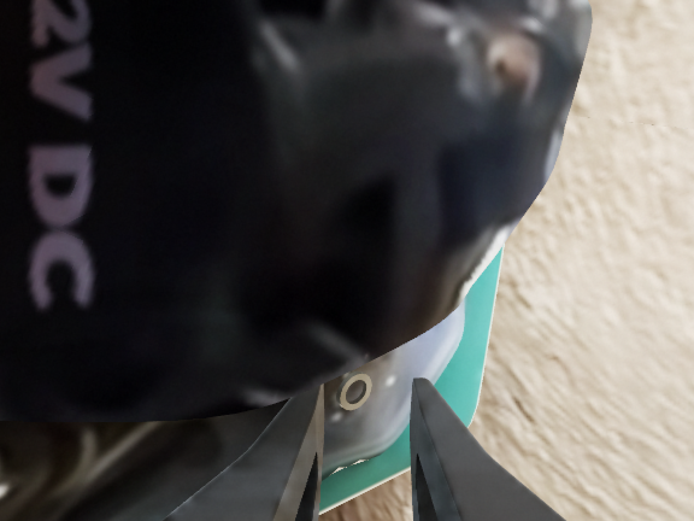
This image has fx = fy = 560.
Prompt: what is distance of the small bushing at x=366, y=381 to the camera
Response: 12.8 centimeters

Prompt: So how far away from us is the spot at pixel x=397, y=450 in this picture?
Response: 15.2 centimeters

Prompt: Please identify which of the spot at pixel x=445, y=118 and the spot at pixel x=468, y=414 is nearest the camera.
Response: the spot at pixel x=445, y=118

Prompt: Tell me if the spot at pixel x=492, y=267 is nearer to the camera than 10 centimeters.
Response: no

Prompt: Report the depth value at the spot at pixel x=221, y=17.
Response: 6.1 centimeters

